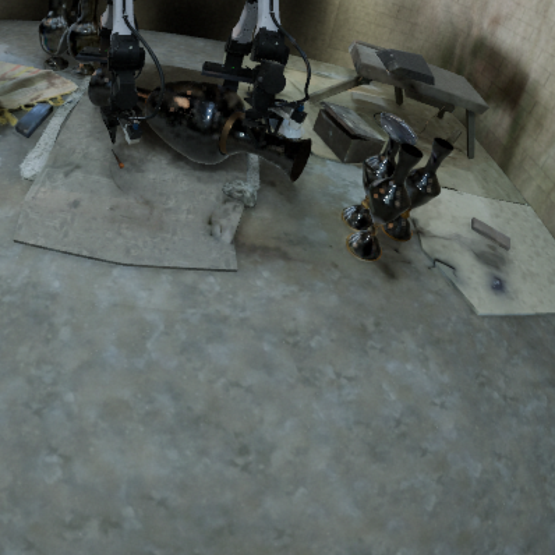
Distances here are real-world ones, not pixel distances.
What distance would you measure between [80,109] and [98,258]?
0.68 metres

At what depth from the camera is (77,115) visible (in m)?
1.11

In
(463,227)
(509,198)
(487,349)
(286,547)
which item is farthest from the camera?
(509,198)

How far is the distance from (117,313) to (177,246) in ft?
0.72

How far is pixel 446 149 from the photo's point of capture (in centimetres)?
89.6

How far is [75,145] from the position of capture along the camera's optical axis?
39.81 inches

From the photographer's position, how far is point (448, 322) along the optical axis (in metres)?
0.96

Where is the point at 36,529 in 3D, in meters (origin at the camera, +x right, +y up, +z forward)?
(-0.350, -0.403, 0.450)

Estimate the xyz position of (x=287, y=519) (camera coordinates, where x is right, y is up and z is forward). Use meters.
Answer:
(0.020, -0.402, 0.579)

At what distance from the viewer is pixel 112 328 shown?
717 millimetres

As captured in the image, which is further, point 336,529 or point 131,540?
point 336,529

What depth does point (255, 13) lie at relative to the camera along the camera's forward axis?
3.217ft

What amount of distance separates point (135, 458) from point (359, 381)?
448 mm

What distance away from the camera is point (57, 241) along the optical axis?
0.79m

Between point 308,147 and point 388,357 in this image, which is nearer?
point 388,357

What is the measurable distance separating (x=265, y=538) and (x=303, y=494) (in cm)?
10.2

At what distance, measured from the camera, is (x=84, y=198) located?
0.90 metres
